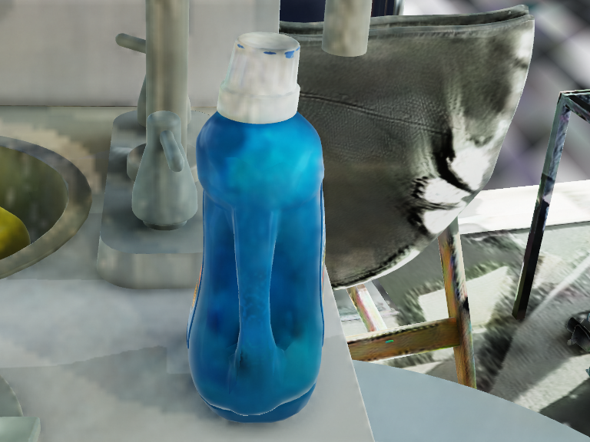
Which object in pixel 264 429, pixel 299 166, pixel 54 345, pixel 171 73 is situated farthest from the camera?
pixel 171 73

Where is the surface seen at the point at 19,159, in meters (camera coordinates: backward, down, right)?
(-0.494, -0.033, -0.148)

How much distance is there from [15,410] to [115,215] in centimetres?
12.6

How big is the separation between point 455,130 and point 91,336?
1385 mm

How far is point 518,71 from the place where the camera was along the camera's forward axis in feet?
5.320

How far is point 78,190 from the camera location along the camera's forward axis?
0.455m

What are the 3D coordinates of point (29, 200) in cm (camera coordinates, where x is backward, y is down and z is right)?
(-49.6, -1.1, -14.3)

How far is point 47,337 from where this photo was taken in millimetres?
354

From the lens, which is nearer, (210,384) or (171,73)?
(210,384)

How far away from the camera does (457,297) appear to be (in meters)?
2.108

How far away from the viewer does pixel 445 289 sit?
2.152 m

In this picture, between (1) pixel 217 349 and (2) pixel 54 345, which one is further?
(2) pixel 54 345

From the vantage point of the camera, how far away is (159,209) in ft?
1.267

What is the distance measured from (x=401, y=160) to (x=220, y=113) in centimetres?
140.4

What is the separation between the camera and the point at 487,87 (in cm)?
162.7

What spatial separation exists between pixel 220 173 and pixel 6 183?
10.39 inches

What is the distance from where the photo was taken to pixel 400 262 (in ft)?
6.698
